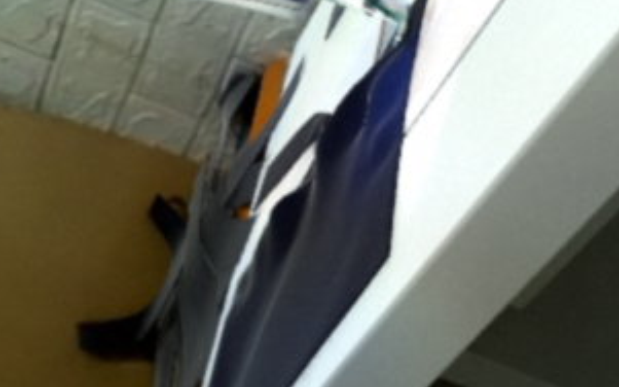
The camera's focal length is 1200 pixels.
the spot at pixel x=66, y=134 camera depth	1236 millimeters
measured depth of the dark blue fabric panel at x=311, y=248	659 millimeters
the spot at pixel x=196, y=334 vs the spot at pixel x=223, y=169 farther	the spot at pixel x=223, y=169
